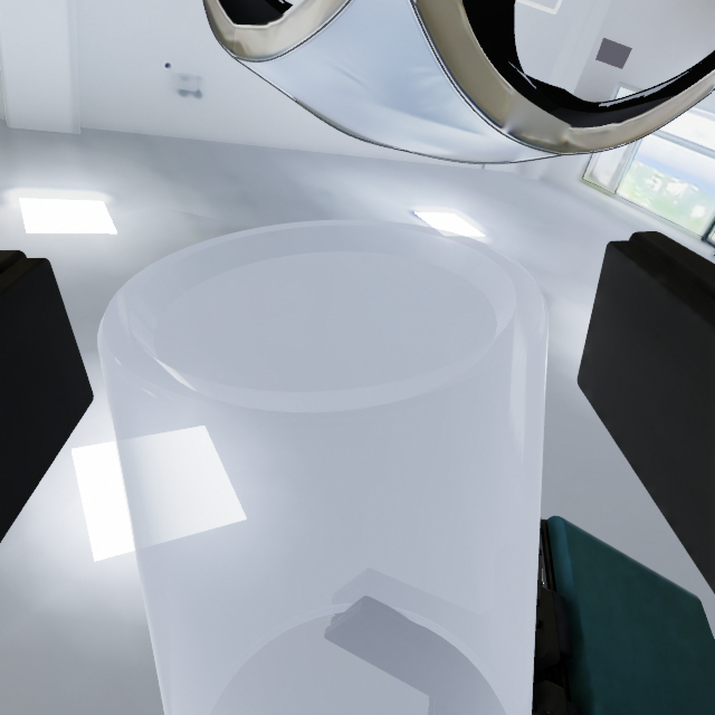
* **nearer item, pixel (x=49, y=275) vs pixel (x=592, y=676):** pixel (x=49, y=275)
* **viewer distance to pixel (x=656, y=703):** 0.196 m
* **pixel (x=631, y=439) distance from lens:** 0.067 m
